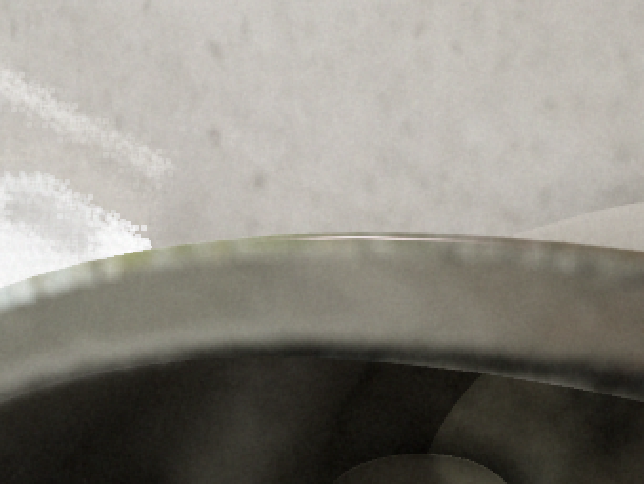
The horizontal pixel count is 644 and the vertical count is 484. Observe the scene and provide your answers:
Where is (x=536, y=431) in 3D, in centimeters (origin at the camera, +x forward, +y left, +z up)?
(13.0, -3.9, -3.4)

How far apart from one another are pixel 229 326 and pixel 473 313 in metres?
0.01

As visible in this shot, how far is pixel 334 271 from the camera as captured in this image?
0.03m

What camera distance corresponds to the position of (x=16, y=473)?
74mm

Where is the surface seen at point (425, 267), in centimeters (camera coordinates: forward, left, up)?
(2.5, -0.4, -0.1)

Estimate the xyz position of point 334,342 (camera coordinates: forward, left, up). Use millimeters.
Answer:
(28, -1, -4)

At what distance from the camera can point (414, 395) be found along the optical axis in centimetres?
14.4

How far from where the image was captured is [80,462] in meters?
0.08

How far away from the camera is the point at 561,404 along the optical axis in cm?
12.7

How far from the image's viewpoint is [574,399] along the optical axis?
0.12 meters

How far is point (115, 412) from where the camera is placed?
0.249 ft

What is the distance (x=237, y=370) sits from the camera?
90mm

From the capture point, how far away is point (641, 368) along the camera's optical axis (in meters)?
0.02
